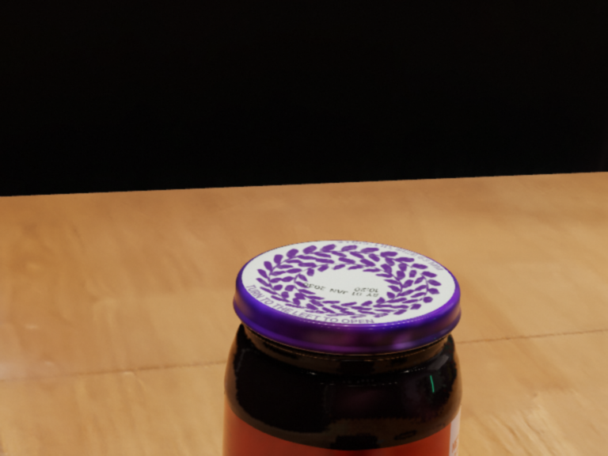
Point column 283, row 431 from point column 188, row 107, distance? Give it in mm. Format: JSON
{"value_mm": 505}
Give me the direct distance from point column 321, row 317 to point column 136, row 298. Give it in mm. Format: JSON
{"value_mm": 344}
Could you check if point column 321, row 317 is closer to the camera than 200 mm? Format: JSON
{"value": false}
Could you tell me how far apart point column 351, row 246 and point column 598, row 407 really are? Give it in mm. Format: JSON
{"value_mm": 235}
